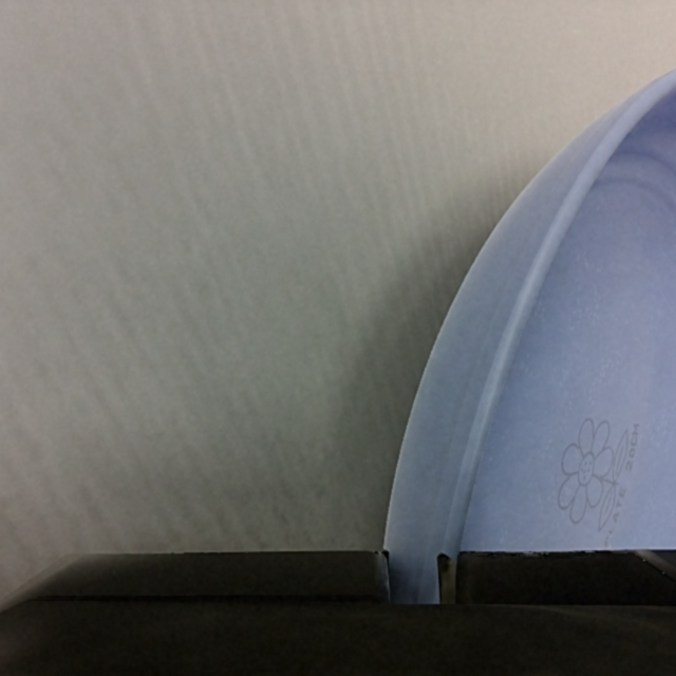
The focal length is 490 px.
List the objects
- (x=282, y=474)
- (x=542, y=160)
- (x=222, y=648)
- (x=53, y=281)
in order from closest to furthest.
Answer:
(x=222, y=648) < (x=53, y=281) < (x=282, y=474) < (x=542, y=160)

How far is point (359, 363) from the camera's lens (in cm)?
11.3

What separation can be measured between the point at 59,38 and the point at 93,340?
45 mm

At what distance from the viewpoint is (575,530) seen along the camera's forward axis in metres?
0.138

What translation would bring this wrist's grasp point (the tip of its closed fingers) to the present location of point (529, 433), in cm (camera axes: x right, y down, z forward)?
(3.6, -2.5, 2.5)

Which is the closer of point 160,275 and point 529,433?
point 160,275

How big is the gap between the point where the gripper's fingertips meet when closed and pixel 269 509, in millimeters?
29

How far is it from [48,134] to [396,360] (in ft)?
0.272

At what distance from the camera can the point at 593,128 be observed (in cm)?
8.2

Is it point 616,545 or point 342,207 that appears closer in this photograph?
point 342,207

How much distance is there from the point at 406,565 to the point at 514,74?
131mm

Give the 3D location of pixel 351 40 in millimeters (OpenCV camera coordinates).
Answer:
(3, -62, 102)

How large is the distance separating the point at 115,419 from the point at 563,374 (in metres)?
0.103

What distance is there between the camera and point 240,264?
0.304ft

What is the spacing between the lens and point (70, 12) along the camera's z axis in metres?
0.072

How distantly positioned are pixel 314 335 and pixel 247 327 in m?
0.016

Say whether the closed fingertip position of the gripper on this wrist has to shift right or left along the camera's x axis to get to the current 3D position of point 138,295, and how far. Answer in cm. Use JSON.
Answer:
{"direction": "left", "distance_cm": 4.3}

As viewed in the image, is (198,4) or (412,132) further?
(412,132)

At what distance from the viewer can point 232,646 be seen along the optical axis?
1.7 cm

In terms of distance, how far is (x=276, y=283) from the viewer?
0.321 feet

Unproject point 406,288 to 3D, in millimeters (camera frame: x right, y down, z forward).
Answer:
(17, -12, 120)

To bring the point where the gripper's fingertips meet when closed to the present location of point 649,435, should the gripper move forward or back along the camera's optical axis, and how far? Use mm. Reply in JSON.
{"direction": "forward", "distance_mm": 68}

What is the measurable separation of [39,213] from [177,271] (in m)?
0.022

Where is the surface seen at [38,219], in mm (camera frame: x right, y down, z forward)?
(-45, -18, 72)

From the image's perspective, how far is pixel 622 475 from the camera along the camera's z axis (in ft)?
0.500

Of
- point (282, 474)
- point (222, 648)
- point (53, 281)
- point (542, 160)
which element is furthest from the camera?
point (542, 160)

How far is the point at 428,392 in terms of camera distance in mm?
76
